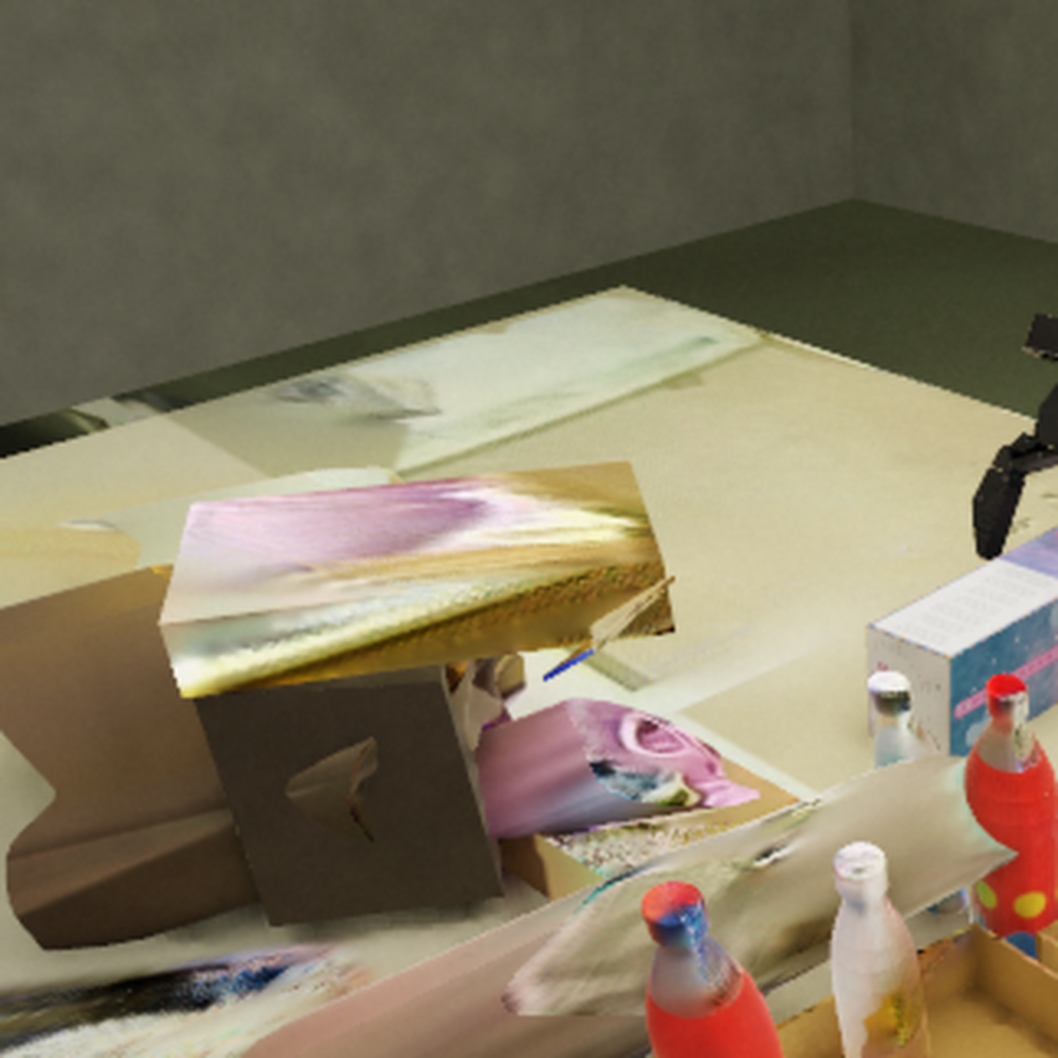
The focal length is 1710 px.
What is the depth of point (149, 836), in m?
1.134
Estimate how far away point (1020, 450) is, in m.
1.429
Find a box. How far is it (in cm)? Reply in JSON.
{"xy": [257, 597], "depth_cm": 107.1}
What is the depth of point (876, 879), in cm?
91.8
